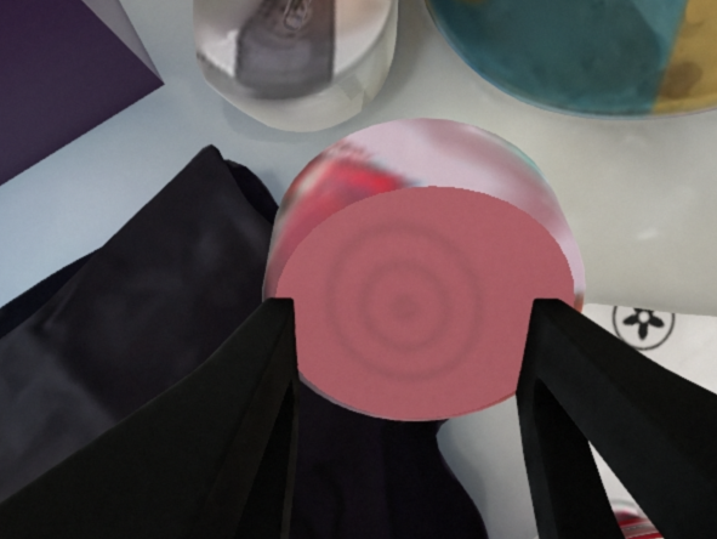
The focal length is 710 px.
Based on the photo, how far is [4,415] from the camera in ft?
0.84

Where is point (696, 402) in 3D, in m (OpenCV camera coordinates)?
(0.032, 0.013, 0.068)

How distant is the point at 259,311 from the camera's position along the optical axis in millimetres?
95

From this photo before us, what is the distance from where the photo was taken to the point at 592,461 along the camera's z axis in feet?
0.32

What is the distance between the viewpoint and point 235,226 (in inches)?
11.53

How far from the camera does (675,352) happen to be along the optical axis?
312 mm

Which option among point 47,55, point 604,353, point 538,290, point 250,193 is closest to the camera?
point 604,353

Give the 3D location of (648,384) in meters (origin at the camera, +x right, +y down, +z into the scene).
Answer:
(0.029, 0.012, 0.072)

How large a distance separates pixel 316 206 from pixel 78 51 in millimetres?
247

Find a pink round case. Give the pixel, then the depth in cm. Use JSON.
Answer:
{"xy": [388, 332], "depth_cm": 10.5}

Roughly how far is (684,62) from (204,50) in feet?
0.72

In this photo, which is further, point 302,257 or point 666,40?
point 666,40

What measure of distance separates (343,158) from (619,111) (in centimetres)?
27.2

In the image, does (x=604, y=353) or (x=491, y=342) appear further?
(x=491, y=342)

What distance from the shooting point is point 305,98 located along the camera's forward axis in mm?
297

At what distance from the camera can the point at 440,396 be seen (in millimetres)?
113

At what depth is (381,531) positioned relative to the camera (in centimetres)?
27.7

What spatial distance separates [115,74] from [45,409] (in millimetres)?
158
